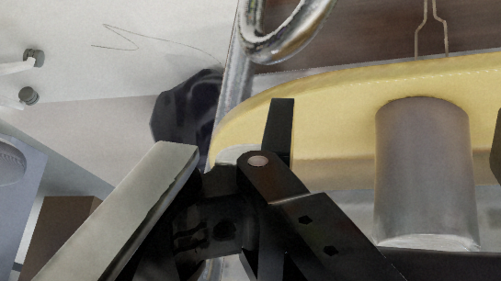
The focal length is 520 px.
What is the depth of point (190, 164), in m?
0.111
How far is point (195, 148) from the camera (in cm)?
11.4
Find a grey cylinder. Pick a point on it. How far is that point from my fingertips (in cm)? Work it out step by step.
Where the fingertips would meet: pixel (391, 116), depth ~ 16.7 cm
Grey cylinder: pixel (427, 154), depth ~ 21.5 cm
Ahead = object depth - fingertip depth = 21.5 - 16.7 = 4.8 cm
Right of the fingertips ~ 2.5 cm
Down from the fingertips ~ 1.6 cm
Straight-line distance = sqrt(ahead**2 + right**2 + down**2) = sqrt(4.8**2 + 2.5**2 + 1.6**2) = 5.6 cm
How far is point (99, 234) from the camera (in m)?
0.087
